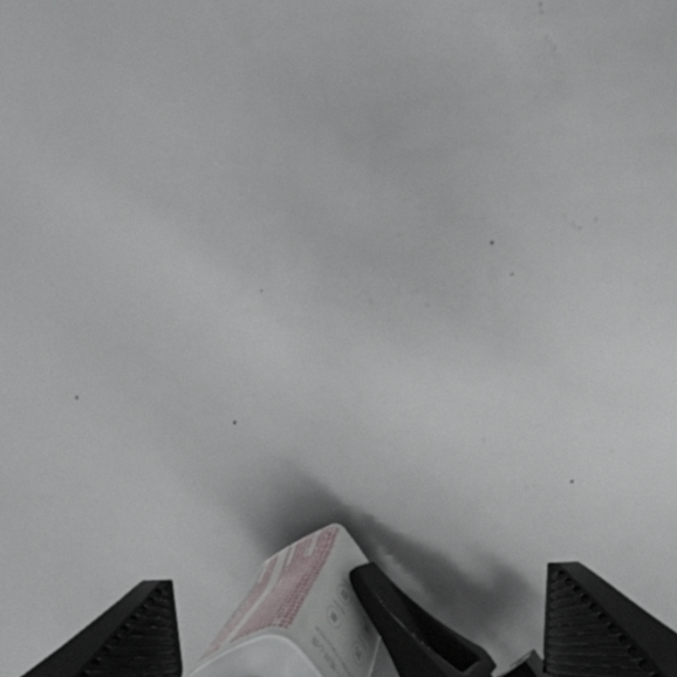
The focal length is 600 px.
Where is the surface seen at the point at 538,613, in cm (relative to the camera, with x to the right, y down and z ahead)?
(10.3, 14.1, 29.7)

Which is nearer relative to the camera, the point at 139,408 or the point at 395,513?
the point at 395,513

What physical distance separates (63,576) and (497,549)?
0.297m

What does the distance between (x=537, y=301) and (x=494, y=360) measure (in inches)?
1.32

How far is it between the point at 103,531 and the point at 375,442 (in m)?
0.202

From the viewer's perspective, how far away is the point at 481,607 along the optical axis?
1.009ft

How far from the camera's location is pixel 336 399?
316 mm

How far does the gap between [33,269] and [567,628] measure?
1.192 ft

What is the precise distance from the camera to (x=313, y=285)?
1.014 ft

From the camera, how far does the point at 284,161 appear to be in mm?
303

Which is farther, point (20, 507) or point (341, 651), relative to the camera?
point (20, 507)

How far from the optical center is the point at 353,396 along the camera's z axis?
31.2 cm

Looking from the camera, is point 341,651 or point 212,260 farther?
point 212,260

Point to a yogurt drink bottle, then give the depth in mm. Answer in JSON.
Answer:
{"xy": [316, 616], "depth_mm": 242}

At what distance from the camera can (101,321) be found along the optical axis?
36.2 centimetres

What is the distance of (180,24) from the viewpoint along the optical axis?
309 millimetres

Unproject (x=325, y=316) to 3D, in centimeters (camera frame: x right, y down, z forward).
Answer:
(-0.6, -1.1, 31.0)

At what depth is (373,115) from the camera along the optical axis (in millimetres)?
283
